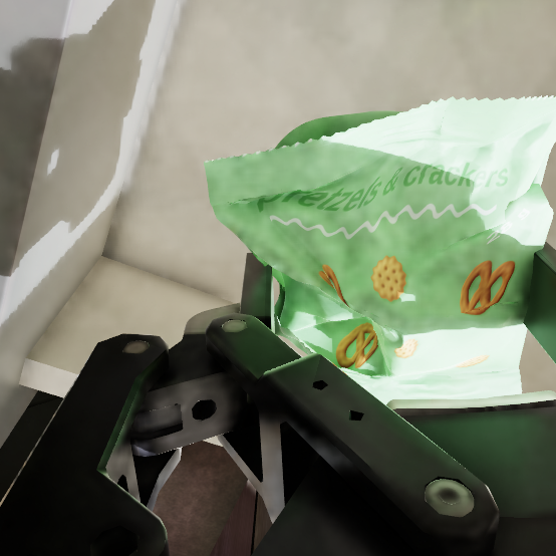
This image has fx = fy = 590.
Of the two, the green snack packet near (336, 207) and point (100, 412), the farther is the green snack packet near (336, 207).
Point (13, 193) sits 14.7 cm from the camera.
Of point (353, 430) and point (365, 195), the one in front from the camera's view is point (353, 430).
Point (334, 154) has a depth from the camera of 12.3 cm.
The image puts point (7, 445) at a depth of 56.2 cm.
Looking through the camera, point (164, 21) is about 22.4 cm away.
